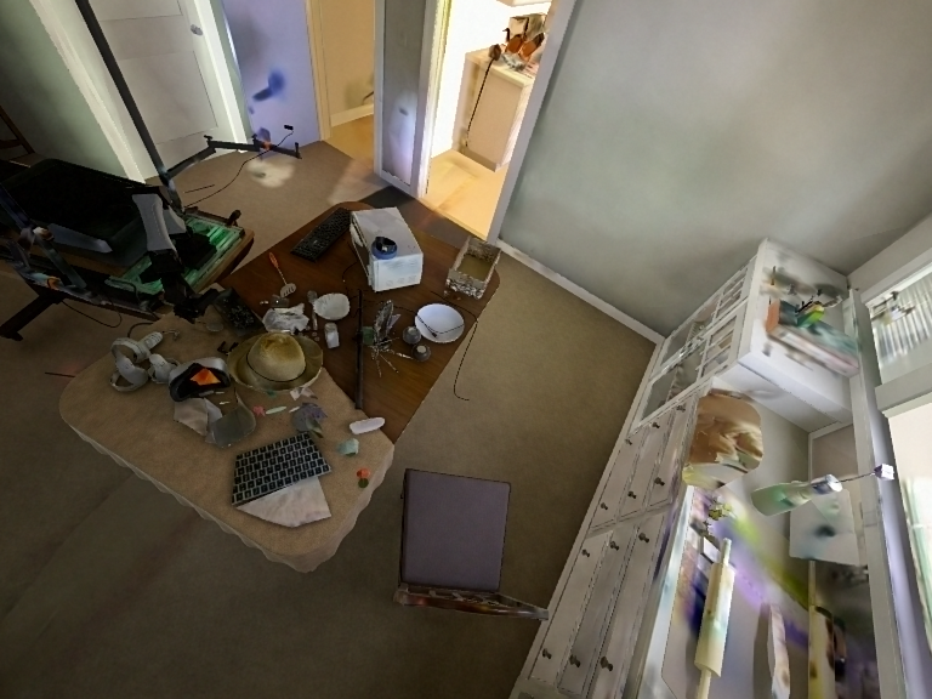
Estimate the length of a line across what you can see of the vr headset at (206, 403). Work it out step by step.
Physical size ~ 32.2 cm
Edges: (184, 362), (228, 445)
Size in pixels = sqrt((228 - 184)**2 + (445 - 362)**2) = 94 px
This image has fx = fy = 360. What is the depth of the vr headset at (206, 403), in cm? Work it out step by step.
Distance from the camera = focal length * physical size / size in pixels = 360 * 32.2 / 94 = 123.3 cm
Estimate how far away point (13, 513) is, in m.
1.563
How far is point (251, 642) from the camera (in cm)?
148.5
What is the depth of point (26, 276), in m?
1.082
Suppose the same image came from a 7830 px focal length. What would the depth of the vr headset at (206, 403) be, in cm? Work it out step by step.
Distance from the camera = focal length * physical size / size in pixels = 7830 * 32.2 / 94 = 2682.2 cm
